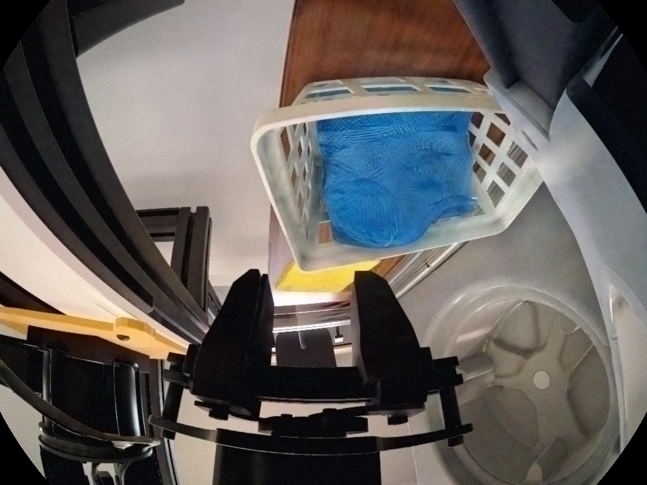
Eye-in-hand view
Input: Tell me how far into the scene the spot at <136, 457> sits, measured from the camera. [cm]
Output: ~9.0 cm
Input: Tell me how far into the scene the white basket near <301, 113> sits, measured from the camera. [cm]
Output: ~6.2 cm
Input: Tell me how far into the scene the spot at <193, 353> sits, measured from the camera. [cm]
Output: ~6.7 cm
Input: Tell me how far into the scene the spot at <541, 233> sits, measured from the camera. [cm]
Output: ~13.8 cm
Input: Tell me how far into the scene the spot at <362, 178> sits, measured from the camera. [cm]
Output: ~14.5 cm
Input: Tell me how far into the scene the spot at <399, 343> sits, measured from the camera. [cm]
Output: ~6.6 cm
